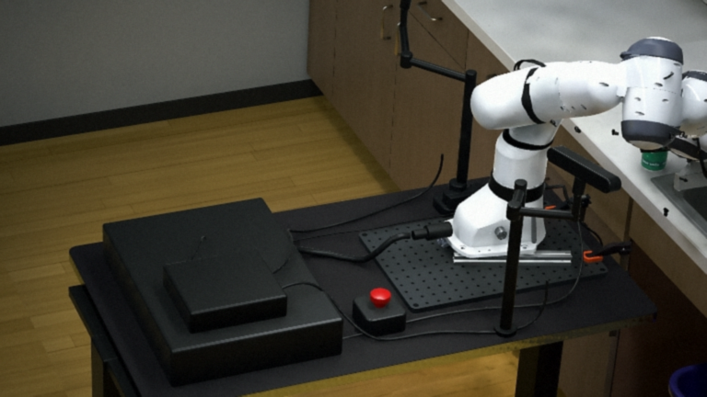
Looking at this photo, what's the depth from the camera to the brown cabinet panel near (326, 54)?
~6.4 metres

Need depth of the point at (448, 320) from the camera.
~4.2 metres

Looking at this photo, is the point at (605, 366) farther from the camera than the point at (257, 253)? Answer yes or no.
Yes

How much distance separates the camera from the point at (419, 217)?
~4.6 metres

